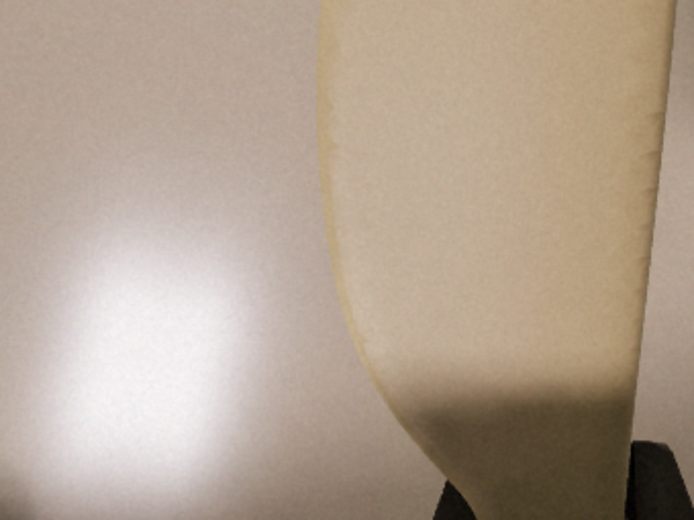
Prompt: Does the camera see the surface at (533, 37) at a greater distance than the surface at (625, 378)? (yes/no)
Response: No.

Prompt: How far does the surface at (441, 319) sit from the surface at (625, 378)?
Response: Approx. 0.5 inches.

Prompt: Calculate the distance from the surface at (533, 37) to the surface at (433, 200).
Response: Approx. 0.5 inches.

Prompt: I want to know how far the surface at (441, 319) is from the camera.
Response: Approx. 3.4 inches.

